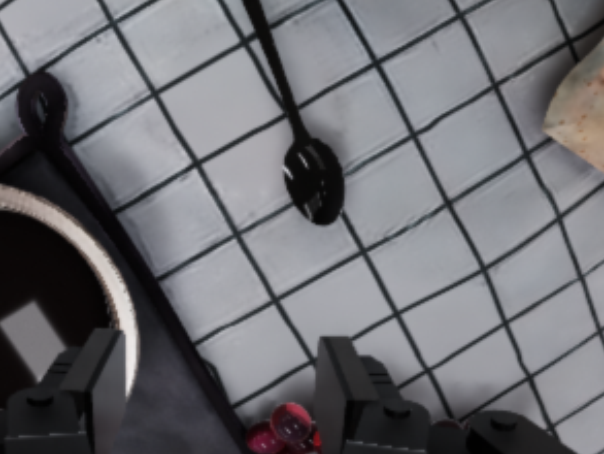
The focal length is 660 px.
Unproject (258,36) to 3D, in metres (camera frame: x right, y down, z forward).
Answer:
(-0.019, -0.086, 0.287)

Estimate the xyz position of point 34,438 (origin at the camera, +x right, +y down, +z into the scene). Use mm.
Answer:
(-38, 31, 85)

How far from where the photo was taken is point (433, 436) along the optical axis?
0.115 m

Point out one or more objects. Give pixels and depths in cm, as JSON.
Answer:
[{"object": "black spoon", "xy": [314, 178], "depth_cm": 30.4}]

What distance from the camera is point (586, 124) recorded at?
28.7cm

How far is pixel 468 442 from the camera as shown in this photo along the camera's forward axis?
0.109 meters

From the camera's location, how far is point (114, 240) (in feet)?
0.966

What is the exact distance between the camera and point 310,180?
304 mm

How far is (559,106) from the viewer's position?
290 millimetres

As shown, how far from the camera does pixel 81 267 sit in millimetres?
283

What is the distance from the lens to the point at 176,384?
31.3 cm
